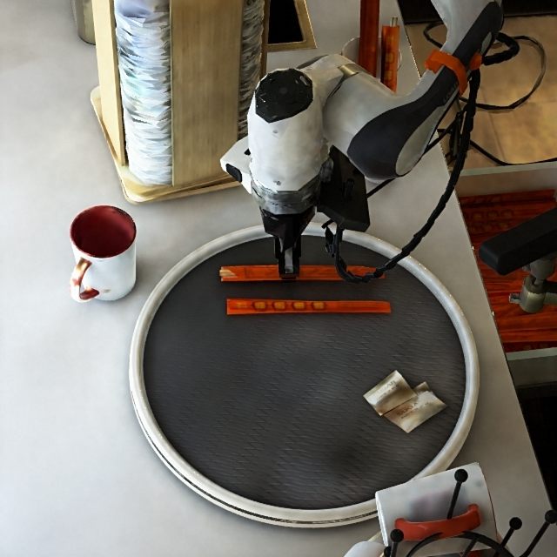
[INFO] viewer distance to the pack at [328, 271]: 1.82 m
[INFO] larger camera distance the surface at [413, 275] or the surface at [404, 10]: the surface at [404, 10]
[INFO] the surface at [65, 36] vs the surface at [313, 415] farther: the surface at [65, 36]
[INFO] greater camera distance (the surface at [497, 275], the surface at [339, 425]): the surface at [497, 275]
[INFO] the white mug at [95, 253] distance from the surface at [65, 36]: 0.45 m
